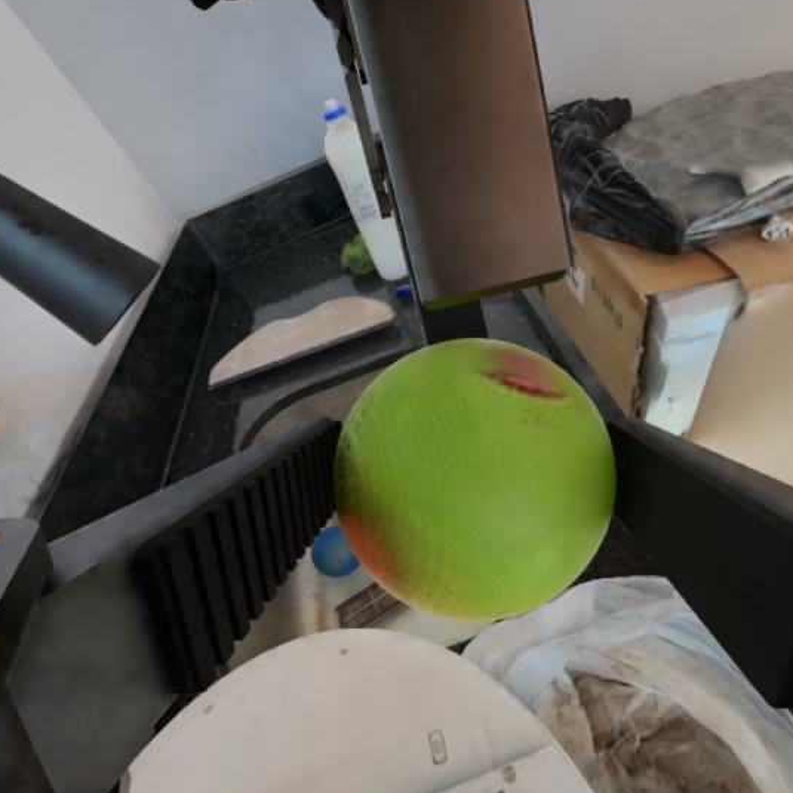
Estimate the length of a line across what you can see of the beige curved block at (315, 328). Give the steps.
True span ≈ 27.9 cm
Opposite edges: (214, 365), (386, 303)
Apparent span = √((386 - 214)² + (365 - 303)²) = 183 px
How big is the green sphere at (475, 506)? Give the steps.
True span ≈ 5.9 cm
Opposite edges: (475, 337), (475, 621)
Apparent span = 621 - 337 = 284 px
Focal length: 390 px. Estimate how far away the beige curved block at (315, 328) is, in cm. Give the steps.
Depth = focal length · true span / apparent span = 390 · 27.9 / 183 = 59.5 cm
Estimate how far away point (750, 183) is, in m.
0.572
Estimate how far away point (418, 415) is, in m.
0.073
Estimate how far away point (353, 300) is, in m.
0.604
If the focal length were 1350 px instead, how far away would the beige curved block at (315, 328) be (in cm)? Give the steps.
Depth = focal length · true span / apparent span = 1350 · 27.9 / 183 = 205.8 cm
